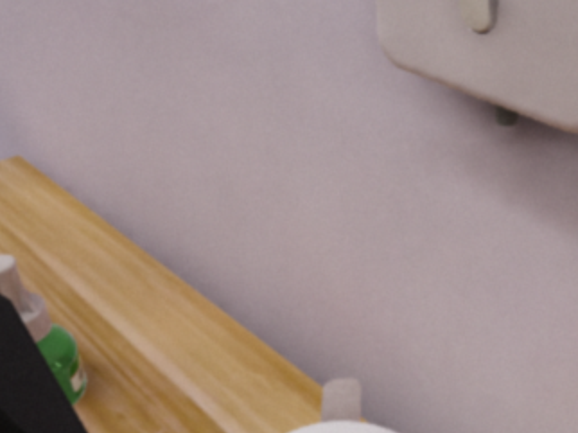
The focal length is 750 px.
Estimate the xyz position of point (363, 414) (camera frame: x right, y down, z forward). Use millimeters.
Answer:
(43, 115, 427)

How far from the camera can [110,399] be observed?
40.2 cm

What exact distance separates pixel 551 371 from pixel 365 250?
10.7 cm

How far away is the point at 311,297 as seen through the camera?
41.9 cm

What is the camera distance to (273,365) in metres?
0.42

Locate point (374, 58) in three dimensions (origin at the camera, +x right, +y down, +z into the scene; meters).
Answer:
(0.035, -0.063, 0.309)

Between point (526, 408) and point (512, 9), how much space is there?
0.597ft

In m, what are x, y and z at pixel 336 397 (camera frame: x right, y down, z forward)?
(0.008, 0.030, 0.122)

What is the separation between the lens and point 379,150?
0.33m

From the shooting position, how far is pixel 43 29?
541mm

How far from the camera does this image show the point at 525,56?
0.21 m

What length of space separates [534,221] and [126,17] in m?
0.27

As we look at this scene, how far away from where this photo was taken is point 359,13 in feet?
1.00

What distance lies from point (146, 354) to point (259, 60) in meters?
0.18

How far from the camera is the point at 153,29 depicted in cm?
43.2

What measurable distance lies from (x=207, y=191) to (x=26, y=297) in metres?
0.13

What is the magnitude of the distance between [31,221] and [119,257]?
0.293 ft

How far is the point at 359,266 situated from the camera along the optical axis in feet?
1.22
